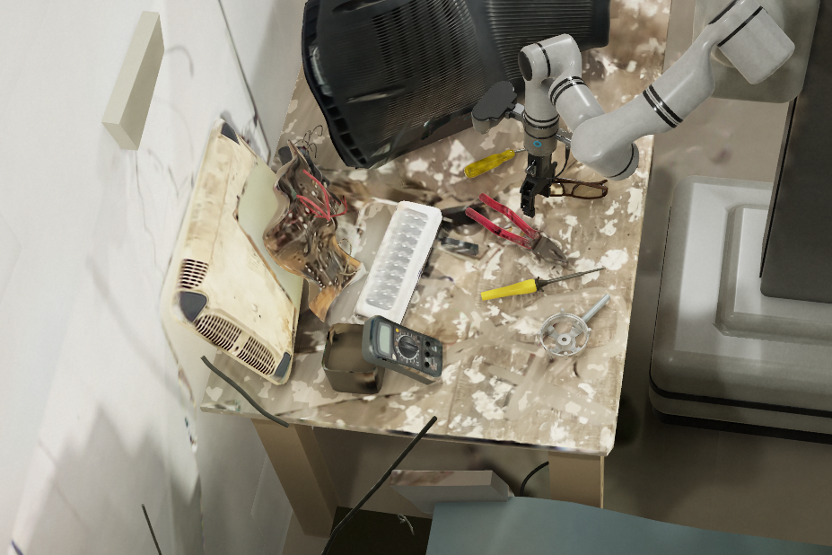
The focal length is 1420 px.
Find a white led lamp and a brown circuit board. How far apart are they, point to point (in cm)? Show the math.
White led lamp: at (376, 294), depth ≈ 242.3 cm
Brown circuit board: at (328, 269), depth ≈ 242.7 cm
Difference in the image plane ≈ 9.2 cm
Depth difference = 242.7 - 242.3 = 0.4 cm
Total distance = √(difference in the image plane² + depth difference²) = √(9.2² + 0.4²) = 9.2 cm
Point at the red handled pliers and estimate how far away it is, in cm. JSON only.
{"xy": [537, 247], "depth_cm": 247.0}
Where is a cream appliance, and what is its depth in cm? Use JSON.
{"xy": [216, 259], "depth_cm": 223.6}
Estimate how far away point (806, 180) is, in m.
2.502
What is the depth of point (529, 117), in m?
2.265
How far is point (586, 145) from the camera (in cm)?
203.5
